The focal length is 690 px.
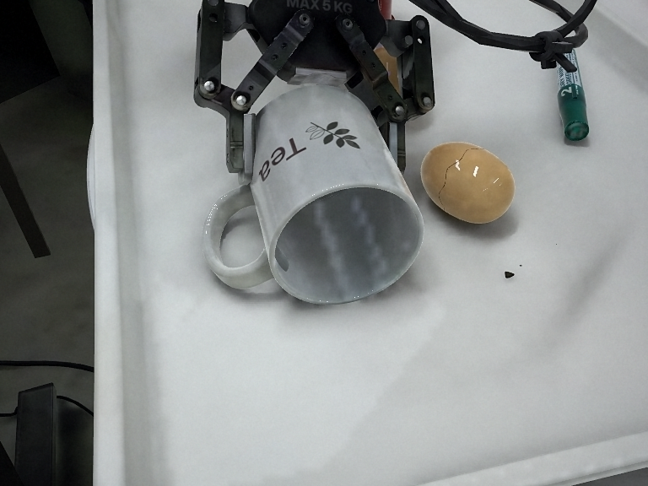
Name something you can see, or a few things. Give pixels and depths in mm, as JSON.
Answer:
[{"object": "egg", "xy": [445, 159], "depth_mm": 412}, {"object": "white printed mug", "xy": [344, 219], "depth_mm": 420}]

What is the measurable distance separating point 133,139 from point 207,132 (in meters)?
0.053

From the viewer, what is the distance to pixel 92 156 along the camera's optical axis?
1.605ft

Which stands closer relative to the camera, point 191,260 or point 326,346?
point 326,346

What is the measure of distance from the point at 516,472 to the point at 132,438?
6.25 inches

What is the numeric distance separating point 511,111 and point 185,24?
31.6 cm

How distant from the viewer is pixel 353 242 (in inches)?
15.94

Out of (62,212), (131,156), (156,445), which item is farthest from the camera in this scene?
(62,212)

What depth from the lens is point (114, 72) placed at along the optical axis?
1.755 feet

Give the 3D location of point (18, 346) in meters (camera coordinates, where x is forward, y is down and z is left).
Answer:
(1.298, 0.195, 0.577)

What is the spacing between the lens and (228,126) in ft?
1.269

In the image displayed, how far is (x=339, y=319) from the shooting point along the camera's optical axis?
368 mm

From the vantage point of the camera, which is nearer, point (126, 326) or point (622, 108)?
point (126, 326)

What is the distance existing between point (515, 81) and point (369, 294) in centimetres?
28.2

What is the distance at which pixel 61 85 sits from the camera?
6.720 feet

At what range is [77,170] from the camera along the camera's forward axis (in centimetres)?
172.4

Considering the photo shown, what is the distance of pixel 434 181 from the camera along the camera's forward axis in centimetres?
41.5

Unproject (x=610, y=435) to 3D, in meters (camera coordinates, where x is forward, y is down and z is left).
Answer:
(0.315, 0.088, -0.131)
